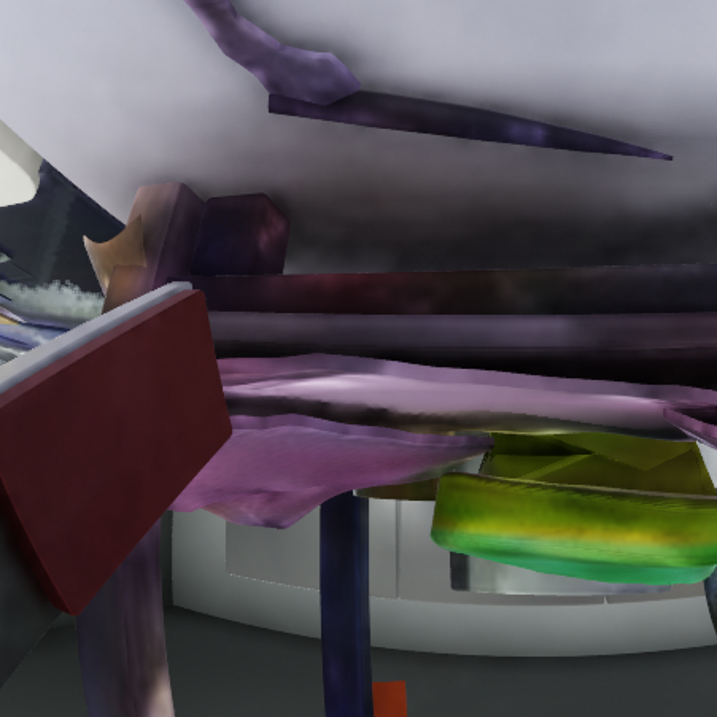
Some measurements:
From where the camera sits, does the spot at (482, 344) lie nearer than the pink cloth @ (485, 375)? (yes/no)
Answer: no
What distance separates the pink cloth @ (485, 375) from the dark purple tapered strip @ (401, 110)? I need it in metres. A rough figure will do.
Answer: roughly 0.07 m
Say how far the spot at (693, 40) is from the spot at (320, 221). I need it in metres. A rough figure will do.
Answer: roughly 0.15 m
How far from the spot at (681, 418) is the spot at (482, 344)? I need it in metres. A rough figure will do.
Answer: roughly 0.06 m
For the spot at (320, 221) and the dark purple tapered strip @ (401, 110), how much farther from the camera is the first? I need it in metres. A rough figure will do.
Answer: roughly 0.09 m
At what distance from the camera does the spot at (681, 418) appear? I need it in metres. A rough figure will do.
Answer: roughly 0.13 m
